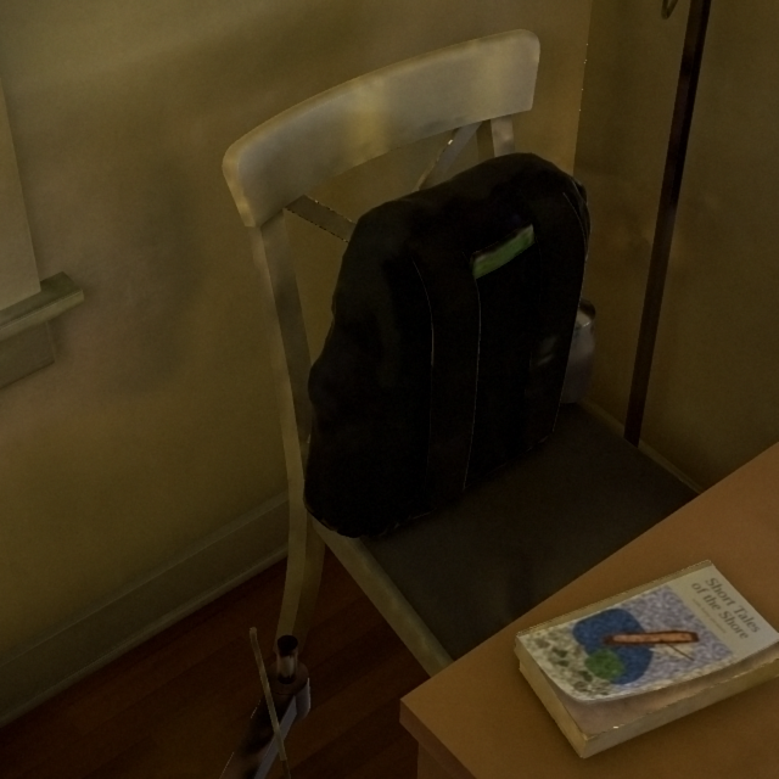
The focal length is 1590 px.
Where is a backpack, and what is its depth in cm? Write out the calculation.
Position in the image: (437, 382)
Endpoints: (445, 501), (459, 173)
Size in the image = √((459 - 445)² + (501 - 173)²) = 328 px
Actual size ≈ 38.4 cm
Depth = focal length · actual size / size in the image = 1590 · 38.4 / 328 = 186.1 cm
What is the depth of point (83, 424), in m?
2.033
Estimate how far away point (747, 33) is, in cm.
201.2
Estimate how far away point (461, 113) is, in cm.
185.8
